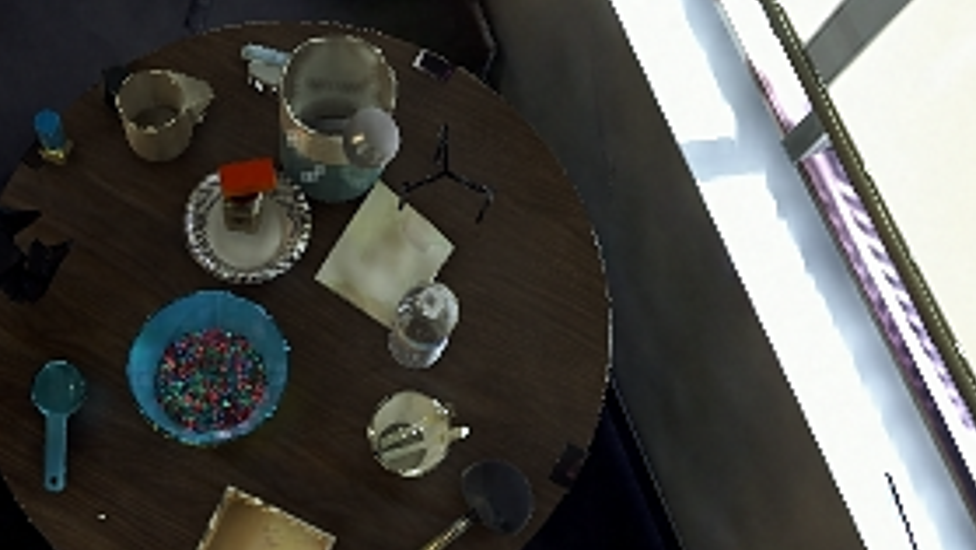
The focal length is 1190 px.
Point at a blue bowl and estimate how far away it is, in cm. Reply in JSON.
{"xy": [169, 331], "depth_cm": 134.8}
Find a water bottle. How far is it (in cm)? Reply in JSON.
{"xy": [425, 348], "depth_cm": 130.3}
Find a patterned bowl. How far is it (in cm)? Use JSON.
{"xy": [267, 250], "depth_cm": 144.4}
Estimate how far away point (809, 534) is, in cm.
171.3
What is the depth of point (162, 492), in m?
1.351
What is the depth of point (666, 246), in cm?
189.4
